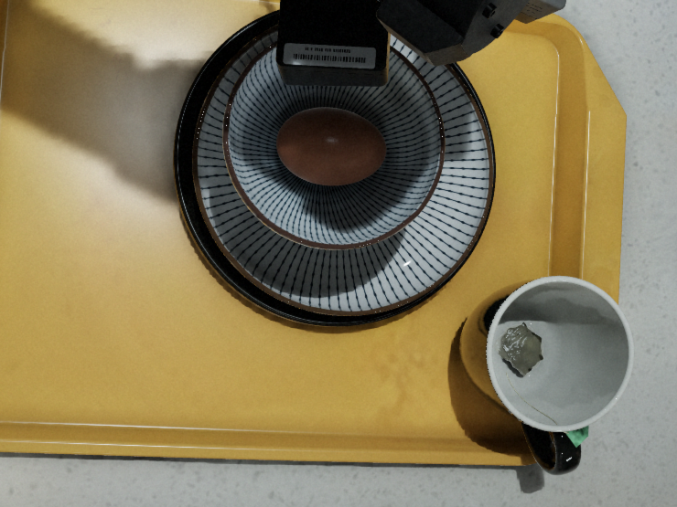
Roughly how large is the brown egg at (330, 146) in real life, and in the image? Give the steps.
Physical size ≈ 5.9 cm
Edges: (276, 146), (386, 146)
Size in the image = 386 - 276 = 110 px
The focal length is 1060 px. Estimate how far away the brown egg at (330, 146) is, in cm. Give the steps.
Distance from the camera = focal length * physical size / size in the image = 1060 * 5.9 / 110 = 56.9 cm
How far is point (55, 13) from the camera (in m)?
0.63
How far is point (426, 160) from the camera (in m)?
0.57
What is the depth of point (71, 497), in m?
0.62
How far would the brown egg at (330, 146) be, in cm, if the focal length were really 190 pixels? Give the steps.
Distance from the camera = focal length * physical size / size in the image = 190 * 5.9 / 110 = 10.2 cm
